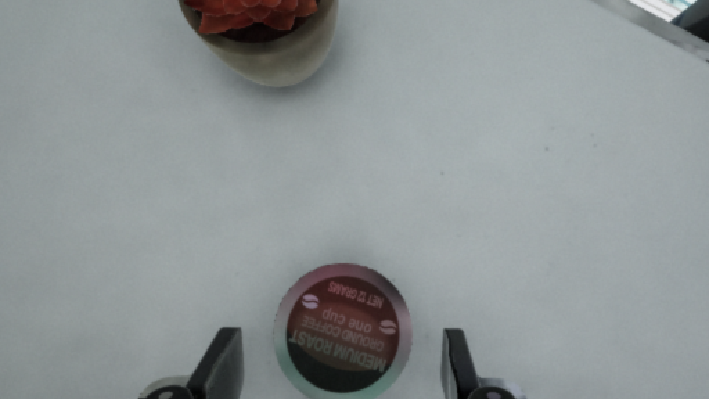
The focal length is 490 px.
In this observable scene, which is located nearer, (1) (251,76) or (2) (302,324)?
(2) (302,324)

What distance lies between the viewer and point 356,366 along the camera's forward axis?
0.173 meters

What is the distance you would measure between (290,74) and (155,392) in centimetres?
13.0

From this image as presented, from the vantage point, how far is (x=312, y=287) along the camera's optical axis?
0.582ft

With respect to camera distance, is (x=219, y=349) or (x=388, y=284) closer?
(x=219, y=349)

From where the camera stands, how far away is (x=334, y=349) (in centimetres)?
17.4

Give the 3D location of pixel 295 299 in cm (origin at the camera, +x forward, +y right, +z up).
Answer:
(17.7, -2.1, -3.6)

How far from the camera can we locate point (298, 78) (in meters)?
0.220

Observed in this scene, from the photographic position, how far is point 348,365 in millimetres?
174

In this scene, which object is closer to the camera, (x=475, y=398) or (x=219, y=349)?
(x=475, y=398)

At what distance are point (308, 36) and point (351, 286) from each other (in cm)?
9.3

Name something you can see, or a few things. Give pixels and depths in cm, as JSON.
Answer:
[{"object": "small container", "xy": [259, 21], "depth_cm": 17.9}]

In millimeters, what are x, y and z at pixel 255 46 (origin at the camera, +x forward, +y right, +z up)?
(181, -36, 56)

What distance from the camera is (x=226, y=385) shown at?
0.155 meters

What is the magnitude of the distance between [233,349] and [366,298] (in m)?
0.047

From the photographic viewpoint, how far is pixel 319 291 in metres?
0.177

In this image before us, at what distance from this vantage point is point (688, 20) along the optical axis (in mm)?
682
